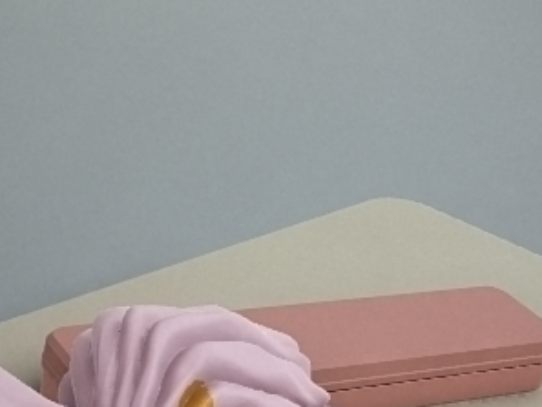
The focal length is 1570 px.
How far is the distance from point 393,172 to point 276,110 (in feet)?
0.348

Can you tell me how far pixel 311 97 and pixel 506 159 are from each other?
172 millimetres

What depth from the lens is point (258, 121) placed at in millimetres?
922

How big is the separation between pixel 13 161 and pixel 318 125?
0.195 metres

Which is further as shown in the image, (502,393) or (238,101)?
(238,101)

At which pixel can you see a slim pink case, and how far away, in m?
(437, 396), 0.592 m

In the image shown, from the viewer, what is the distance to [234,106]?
2.983ft

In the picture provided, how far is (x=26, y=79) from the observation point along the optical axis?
0.833 meters

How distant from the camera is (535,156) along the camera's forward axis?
105.2 centimetres

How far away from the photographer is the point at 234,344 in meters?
0.443

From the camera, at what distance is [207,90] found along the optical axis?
0.895 m

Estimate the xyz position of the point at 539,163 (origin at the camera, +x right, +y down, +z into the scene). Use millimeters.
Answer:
(181, -27, 1057)

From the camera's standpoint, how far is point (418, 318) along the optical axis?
0.603 metres

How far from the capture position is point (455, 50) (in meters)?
0.978

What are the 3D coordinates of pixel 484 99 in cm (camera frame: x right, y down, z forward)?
(13.7, -6.7, 100.7)

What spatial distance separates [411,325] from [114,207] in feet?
1.095
